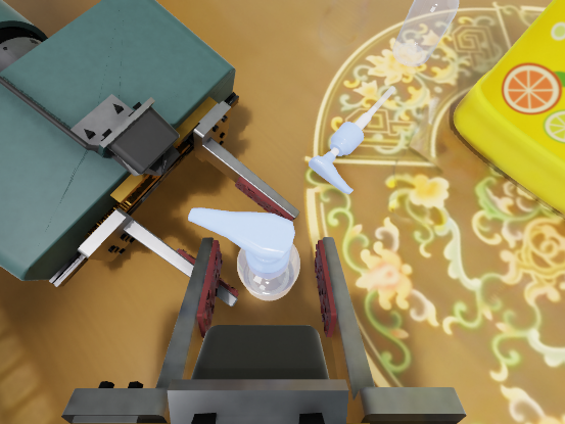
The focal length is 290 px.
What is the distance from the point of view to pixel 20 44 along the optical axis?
139 millimetres

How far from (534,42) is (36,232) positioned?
0.279 metres

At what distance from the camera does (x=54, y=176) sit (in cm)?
12.8

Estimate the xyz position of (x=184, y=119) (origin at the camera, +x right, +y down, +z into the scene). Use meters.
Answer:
(-0.053, -0.050, 0.153)

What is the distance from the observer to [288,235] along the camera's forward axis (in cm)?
10.1

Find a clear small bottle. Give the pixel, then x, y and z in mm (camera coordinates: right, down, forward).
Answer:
(423,17), at (112, -155, 232)

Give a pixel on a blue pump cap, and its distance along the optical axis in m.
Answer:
(246, 228), 0.102 m

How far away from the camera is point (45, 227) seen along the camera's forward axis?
0.123 metres

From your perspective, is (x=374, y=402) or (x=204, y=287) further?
(x=204, y=287)

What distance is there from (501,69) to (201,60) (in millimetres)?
193

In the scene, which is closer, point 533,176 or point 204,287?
point 204,287

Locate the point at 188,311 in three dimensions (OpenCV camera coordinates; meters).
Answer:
(-0.035, 0.036, 0.105)

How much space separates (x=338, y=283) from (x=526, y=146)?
18.4 centimetres

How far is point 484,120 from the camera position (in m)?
0.215

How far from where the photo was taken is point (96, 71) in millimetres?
141

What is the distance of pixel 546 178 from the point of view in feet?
0.682

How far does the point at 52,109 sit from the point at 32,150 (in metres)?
0.022

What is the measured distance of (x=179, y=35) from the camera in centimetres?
15.7

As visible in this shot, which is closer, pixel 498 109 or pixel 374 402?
pixel 374 402
